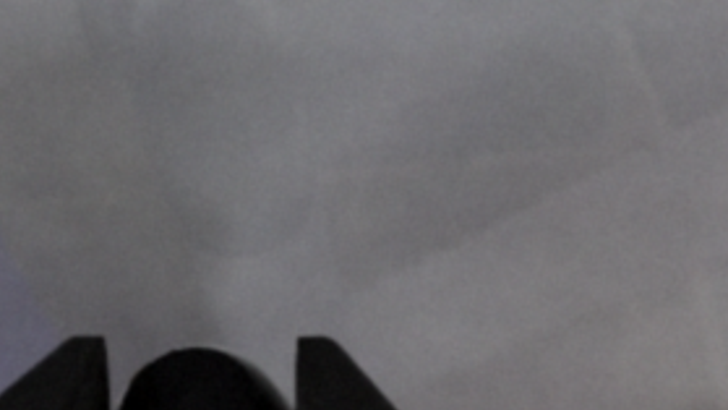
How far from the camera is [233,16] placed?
0.334 feet

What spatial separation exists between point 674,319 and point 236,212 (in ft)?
0.164

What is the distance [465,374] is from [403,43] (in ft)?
0.184

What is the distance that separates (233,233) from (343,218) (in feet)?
0.034

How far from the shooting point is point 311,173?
11.9 centimetres

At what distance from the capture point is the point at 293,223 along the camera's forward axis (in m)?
0.125

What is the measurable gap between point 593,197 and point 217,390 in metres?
0.039

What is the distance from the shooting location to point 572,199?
125mm

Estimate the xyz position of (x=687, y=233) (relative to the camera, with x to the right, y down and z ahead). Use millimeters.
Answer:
(31, 3, 131)

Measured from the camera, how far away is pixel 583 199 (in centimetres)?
12.5

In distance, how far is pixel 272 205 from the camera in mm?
123

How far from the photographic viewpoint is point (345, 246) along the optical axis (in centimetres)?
12.9

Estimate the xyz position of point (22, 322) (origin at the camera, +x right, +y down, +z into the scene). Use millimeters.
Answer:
(-35, 12, 137)

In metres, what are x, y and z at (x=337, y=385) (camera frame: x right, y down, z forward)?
(-0.002, 0.012, 0.095)

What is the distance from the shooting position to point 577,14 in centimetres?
10.5

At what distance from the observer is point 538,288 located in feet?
0.451
